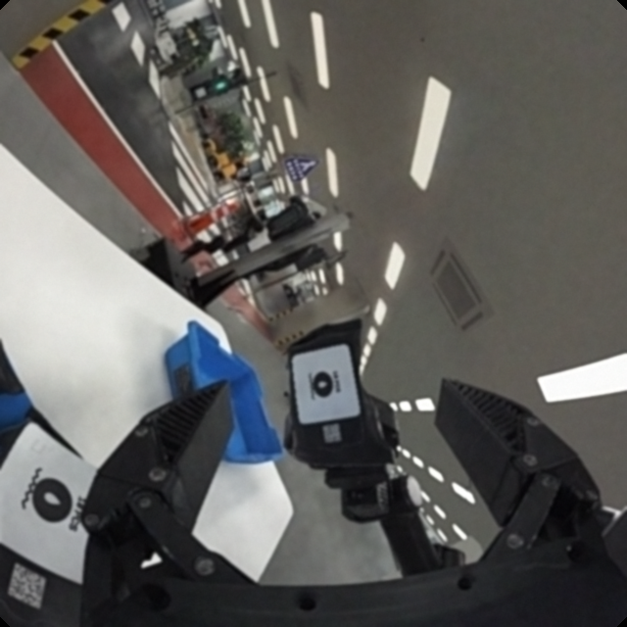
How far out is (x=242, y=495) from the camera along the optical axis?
1.613ft

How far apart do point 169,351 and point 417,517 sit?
0.519 m

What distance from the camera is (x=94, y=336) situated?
0.996 ft

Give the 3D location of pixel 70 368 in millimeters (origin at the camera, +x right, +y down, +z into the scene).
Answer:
(-257, 58, 240)

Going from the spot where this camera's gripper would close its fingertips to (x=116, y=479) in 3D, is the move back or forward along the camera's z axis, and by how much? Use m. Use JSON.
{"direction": "back", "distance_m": 0.093}

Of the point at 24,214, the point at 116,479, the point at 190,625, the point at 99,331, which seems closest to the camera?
the point at 190,625

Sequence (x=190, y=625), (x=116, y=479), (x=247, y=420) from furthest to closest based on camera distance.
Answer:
(x=247, y=420) → (x=116, y=479) → (x=190, y=625)

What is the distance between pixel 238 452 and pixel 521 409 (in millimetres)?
597

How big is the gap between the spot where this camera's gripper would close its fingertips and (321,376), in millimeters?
110

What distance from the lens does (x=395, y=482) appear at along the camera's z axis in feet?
1.449

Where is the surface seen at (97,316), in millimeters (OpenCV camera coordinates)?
(-282, 4, 323)

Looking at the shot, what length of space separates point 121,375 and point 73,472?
27.0cm

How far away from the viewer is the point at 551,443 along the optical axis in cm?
7.1

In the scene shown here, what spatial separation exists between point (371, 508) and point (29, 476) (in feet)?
1.295

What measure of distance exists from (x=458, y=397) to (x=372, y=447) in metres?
0.144

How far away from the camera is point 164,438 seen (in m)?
0.084

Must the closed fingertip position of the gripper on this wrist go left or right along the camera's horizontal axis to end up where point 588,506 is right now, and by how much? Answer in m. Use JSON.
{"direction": "right", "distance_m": 0.062}

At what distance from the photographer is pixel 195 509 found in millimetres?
77

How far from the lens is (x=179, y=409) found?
0.340 ft

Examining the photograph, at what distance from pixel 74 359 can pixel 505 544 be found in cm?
36.9

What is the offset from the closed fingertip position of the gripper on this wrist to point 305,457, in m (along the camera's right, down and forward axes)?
(-0.018, 0.093, 0.097)

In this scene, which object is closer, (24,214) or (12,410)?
(12,410)

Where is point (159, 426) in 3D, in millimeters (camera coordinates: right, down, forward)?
(-53, 39, 89)

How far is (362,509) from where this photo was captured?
353 mm

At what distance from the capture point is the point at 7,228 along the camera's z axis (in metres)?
0.188

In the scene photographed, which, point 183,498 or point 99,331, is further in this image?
point 99,331

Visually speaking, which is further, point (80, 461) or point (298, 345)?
point (298, 345)
